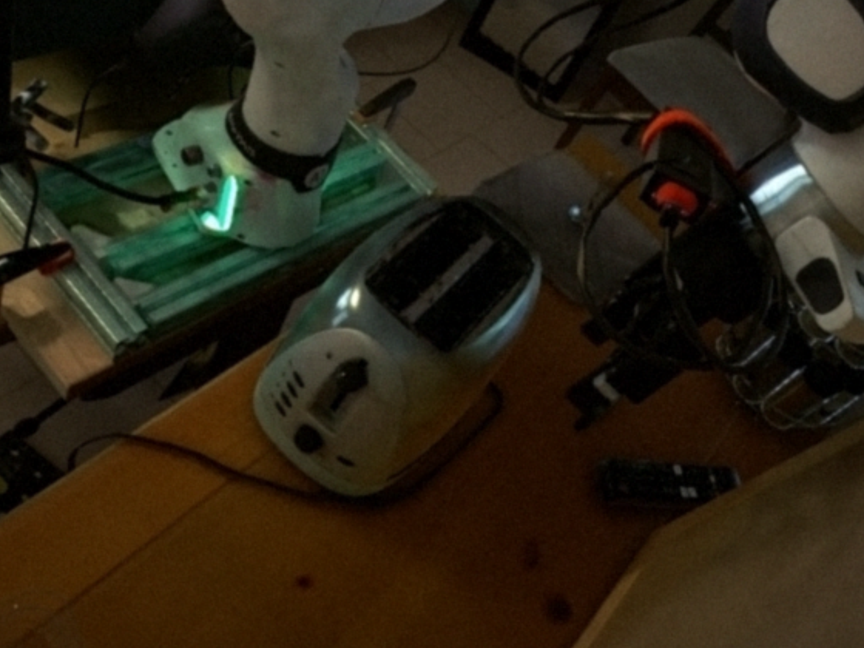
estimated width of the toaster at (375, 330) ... 17 cm
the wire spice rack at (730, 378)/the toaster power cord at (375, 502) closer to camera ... The toaster power cord
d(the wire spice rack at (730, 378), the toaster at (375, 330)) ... 57 cm
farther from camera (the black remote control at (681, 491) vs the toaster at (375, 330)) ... The black remote control
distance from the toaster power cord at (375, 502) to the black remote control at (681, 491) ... 33 cm
